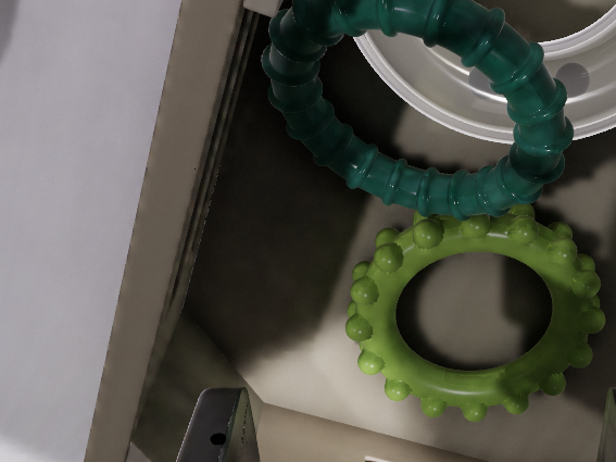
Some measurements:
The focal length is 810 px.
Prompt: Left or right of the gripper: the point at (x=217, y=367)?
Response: Left

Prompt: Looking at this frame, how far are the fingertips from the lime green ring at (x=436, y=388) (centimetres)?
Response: 8.3 centimetres

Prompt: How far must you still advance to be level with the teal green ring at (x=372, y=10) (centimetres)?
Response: 4.0 centimetres

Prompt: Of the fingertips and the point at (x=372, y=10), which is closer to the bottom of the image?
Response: The fingertips

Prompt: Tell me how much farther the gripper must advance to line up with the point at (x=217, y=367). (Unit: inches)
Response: 2.7 inches

